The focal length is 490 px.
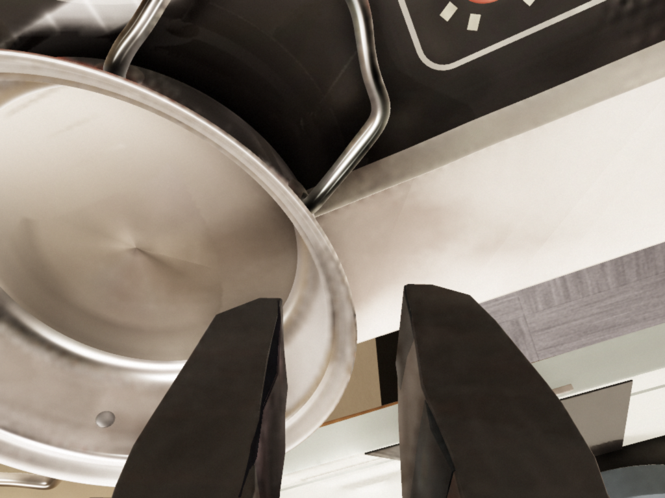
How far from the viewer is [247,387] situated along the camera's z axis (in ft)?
0.22

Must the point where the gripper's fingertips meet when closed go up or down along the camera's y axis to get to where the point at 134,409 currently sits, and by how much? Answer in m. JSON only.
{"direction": "down", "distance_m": 0.025}

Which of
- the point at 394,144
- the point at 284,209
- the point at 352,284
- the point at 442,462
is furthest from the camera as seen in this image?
the point at 352,284

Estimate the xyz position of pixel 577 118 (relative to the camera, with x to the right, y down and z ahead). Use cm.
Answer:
(5.0, -2.7, 9.9)

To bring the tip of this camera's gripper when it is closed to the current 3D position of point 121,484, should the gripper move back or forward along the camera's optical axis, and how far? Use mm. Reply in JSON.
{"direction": "back", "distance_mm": 36}

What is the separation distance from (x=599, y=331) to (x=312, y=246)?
1089 mm

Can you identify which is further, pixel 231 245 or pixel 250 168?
pixel 231 245

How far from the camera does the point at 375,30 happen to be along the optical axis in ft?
0.28

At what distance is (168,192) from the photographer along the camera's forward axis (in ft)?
0.34

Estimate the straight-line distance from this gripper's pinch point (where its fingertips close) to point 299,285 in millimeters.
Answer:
27

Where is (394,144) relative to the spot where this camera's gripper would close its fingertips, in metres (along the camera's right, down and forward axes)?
(0.011, -0.037, 0.007)

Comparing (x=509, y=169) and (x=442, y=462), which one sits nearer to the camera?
(x=442, y=462)

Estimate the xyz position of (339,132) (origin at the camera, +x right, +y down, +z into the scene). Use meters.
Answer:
(0.001, -0.023, 0.097)

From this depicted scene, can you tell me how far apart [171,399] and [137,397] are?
0.237 feet

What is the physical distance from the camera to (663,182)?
0.11m

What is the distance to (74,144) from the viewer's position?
9.7 centimetres

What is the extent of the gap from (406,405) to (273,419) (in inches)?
0.81

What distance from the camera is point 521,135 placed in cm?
10.2

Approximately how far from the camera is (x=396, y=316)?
13.0cm

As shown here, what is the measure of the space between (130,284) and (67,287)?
0.01m

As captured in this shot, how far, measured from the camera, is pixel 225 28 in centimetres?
8.6

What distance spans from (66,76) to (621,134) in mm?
102

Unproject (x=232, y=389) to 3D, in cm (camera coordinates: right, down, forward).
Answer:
(-1.4, 1.9, 6.7)

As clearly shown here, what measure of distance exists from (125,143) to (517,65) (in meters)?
0.08

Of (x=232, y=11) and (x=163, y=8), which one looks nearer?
(x=163, y=8)

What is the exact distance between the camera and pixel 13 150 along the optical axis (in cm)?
9.8

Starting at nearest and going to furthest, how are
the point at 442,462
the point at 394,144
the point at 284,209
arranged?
the point at 442,462, the point at 284,209, the point at 394,144
